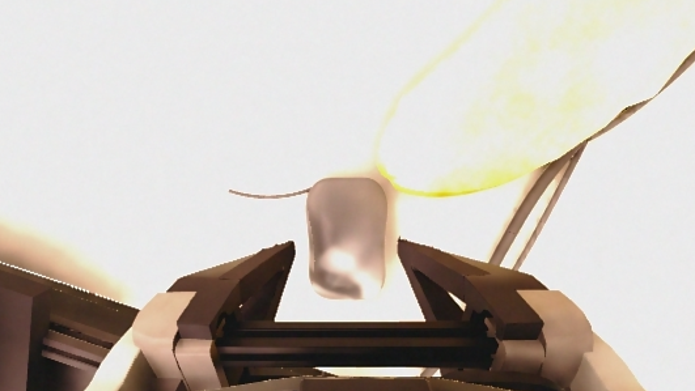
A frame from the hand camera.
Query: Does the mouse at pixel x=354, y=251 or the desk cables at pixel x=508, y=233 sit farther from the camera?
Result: the desk cables
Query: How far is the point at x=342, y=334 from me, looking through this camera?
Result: approximately 0.079 meters
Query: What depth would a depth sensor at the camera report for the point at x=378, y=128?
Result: approximately 0.182 meters
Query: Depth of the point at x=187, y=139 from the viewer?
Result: approximately 0.175 meters
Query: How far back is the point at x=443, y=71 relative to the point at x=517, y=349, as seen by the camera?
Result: approximately 0.081 meters
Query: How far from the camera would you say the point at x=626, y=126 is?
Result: approximately 0.191 meters
